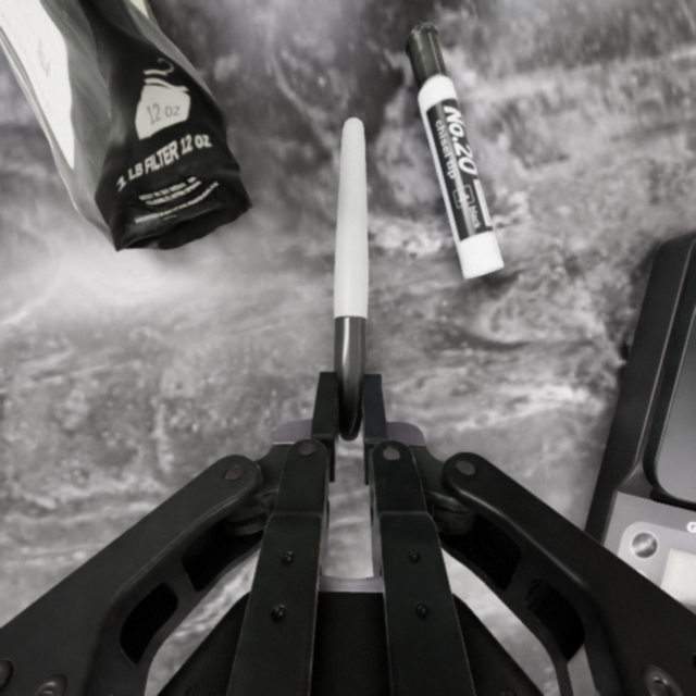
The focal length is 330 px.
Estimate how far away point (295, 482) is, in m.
0.083
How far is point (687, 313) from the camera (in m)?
0.147
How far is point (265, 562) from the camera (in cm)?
6.3
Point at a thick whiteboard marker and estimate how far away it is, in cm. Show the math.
Location: (438, 126)
Endpoints: (433, 79), (484, 274)
Apparent size = √((484 − 433)² + (274 − 79)²) = 202 px
Physical size ≈ 9.3 cm
Depth = focal length × physical size / apparent size = 330 × 9.3 / 202 = 15.2 cm
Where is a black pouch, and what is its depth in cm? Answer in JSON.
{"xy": [87, 82], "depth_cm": 8.7}
